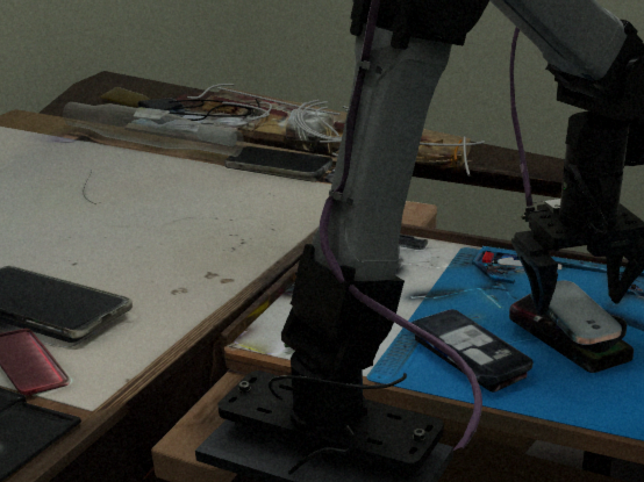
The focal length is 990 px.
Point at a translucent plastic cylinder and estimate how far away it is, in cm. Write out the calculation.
Pixel: (163, 130)
Edges: (150, 146), (156, 111)
Apparent size = sqrt((156 - 150)^2 + (146 - 111)^2) = 36 px
True size: about 5.5 cm
Distance = focal length * true size / apparent size = 990 * 5.5 / 36 = 151.2 cm
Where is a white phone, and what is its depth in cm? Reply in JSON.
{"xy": [565, 300], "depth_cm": 105.9}
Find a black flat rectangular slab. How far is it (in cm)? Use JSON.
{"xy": [23, 440], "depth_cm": 87.9}
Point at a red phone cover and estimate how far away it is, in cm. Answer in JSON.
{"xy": [36, 375], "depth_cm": 98.3}
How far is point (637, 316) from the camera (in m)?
1.111
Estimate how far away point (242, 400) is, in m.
0.909
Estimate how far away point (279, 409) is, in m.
0.895
